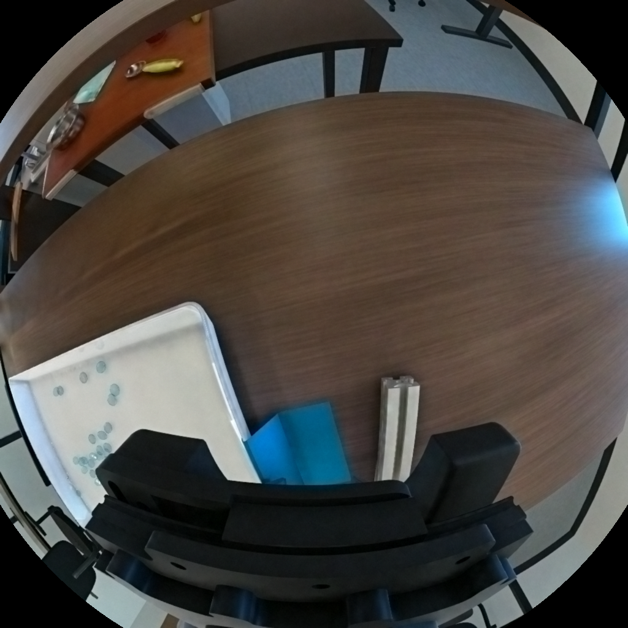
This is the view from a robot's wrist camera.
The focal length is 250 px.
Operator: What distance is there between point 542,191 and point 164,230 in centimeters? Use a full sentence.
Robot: A straight line from point 542,191 to point 164,230 would be 31.0 cm long.
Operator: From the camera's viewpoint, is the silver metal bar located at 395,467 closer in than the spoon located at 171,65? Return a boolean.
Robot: true
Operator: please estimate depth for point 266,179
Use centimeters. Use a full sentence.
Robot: The camera is separated from point 266,179 by 15.0 cm.
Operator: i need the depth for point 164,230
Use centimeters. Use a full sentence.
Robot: The depth of point 164,230 is 15.7 cm.
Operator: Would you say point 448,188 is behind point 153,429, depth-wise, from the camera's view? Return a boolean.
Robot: false
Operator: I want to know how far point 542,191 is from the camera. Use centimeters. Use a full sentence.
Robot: The distance between the lens and point 542,191 is 13.5 cm.
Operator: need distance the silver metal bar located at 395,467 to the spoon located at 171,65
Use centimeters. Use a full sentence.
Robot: Going straight from the silver metal bar located at 395,467 to the spoon located at 171,65 covers 52.8 cm.
